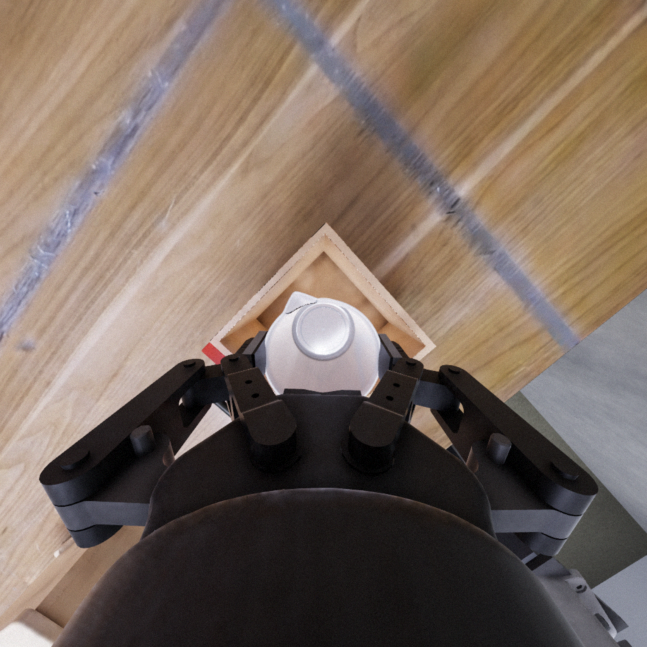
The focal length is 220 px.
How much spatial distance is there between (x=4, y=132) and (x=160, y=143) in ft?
0.466

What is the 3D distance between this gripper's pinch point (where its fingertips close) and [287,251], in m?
0.118

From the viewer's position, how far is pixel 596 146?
0.676 feet

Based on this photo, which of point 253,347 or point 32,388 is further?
point 32,388

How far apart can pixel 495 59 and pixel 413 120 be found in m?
0.083

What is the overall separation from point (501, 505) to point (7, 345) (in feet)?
1.430

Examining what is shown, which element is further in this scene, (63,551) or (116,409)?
(63,551)

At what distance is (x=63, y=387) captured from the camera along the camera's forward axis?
0.251 meters

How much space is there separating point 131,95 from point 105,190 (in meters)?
0.087

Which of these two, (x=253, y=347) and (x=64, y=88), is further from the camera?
(x=64, y=88)

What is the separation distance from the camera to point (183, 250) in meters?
0.222

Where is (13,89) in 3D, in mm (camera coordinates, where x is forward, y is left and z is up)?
(193, 275, 208)

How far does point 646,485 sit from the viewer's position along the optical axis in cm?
89.7

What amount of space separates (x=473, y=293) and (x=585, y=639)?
1.431ft

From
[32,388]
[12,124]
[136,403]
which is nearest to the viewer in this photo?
[136,403]

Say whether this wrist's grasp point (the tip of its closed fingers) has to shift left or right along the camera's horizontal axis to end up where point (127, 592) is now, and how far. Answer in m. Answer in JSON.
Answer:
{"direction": "left", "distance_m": 0.019}

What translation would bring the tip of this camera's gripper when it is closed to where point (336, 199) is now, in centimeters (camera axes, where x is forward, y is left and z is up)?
(6.0, -1.3, 13.6)

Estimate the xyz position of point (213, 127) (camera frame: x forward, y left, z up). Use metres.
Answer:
(0.200, 0.101, 0.181)

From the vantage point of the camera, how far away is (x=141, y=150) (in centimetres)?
20.3

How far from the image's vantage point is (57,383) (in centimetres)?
25.0

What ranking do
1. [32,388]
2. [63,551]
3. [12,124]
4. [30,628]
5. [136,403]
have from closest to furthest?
[136,403] → [30,628] → [12,124] → [32,388] → [63,551]

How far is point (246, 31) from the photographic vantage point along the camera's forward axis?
0.611 feet

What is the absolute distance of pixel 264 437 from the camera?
5.4 cm

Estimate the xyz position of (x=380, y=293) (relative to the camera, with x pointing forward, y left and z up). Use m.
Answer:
(0.144, -0.038, 0.020)

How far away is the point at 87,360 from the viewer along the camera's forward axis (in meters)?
0.244

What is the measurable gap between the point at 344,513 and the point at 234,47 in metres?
0.318

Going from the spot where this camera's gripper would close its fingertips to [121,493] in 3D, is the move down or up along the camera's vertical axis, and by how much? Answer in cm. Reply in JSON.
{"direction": "down", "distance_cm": 2.8}
